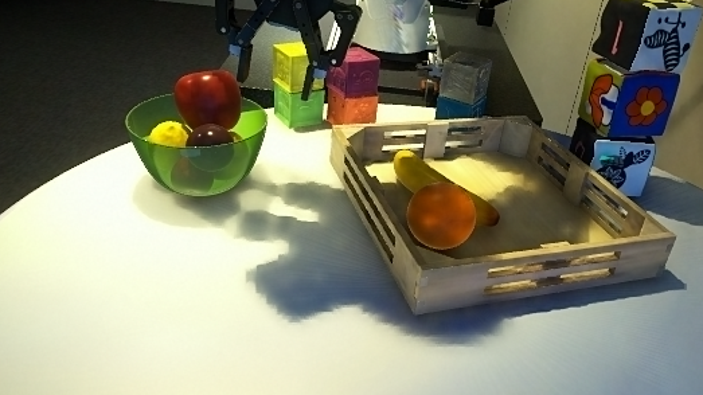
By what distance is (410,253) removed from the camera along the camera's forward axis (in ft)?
1.813

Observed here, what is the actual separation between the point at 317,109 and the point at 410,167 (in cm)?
22.2

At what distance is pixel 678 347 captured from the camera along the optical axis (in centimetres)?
54.7

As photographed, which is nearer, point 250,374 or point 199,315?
point 250,374

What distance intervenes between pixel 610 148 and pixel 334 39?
0.677 m

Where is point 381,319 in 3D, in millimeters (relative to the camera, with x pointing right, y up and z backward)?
(27, -108, -552)

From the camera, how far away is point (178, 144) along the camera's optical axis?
2.268 feet

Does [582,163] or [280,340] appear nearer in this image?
[280,340]

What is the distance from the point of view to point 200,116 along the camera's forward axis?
0.689 meters

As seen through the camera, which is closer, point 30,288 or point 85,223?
point 30,288

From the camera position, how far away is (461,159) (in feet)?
2.727

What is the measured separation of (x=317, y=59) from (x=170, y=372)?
31.3cm

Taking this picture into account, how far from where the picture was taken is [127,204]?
0.679 m

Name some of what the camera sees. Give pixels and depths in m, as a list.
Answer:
- wooden tray [539,207]: 0.736 m
- red apple [192,97]: 0.684 m
- orange fruit [450,207]: 0.605 m
- gray toy block [459,73]: 0.856 m

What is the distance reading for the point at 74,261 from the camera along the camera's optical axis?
0.591 m

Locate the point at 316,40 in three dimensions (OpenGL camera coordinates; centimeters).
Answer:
(-3.4, 15.2, -59.5)

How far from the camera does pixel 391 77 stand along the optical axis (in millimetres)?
1163

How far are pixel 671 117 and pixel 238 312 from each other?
1490 millimetres
